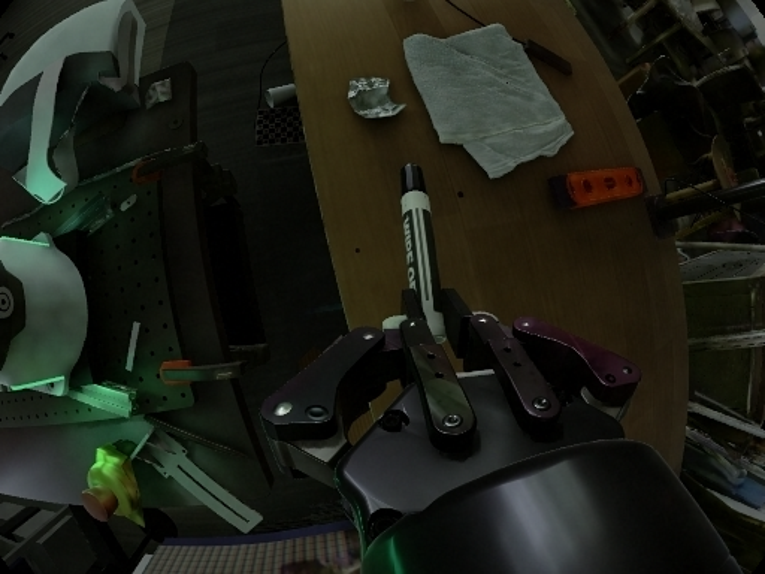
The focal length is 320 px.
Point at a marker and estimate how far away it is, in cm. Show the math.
Location: (416, 247)
Endpoints: (408, 269), (437, 266)
Size in pixels = √((437 − 408)² + (269 − 266)²) = 29 px
True size ≈ 1.6 cm
Depth = focal length × true size / size in pixels = 320 × 1.6 / 29 = 17.7 cm
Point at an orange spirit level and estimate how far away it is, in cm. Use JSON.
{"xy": [604, 181], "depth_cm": 38.2}
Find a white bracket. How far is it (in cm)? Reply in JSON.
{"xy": [159, 449], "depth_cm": 28.3}
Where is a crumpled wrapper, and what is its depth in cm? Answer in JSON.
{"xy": [375, 100], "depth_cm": 31.8}
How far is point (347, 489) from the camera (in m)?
0.064
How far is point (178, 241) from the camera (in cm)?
31.0
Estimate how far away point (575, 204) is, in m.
0.350
